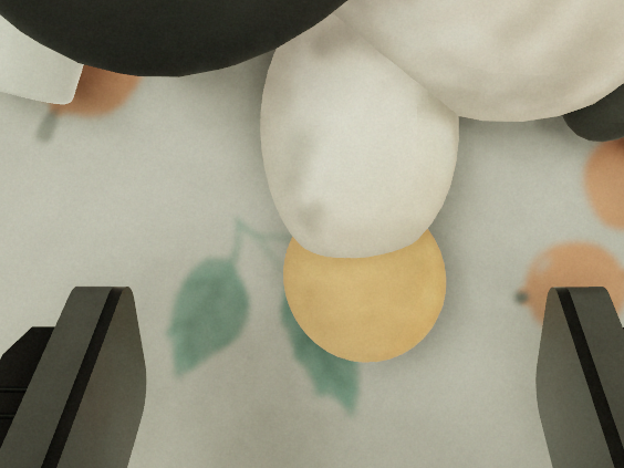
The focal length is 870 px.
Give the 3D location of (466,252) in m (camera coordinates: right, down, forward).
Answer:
(0.033, 0.004, 0.186)

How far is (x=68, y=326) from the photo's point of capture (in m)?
0.110

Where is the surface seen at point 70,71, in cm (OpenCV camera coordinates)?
(-4.4, -3.0, 15.8)

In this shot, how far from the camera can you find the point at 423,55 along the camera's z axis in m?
0.129

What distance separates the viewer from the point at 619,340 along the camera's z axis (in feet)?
0.342

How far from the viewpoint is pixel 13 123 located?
7.40 inches

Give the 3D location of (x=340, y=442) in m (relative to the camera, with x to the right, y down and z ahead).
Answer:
(0.006, 0.044, 0.192)

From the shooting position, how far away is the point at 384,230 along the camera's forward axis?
0.144 meters

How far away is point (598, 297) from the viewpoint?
0.111 meters

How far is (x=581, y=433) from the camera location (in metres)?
0.102

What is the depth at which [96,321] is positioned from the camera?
0.110 metres

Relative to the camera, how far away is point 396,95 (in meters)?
0.135
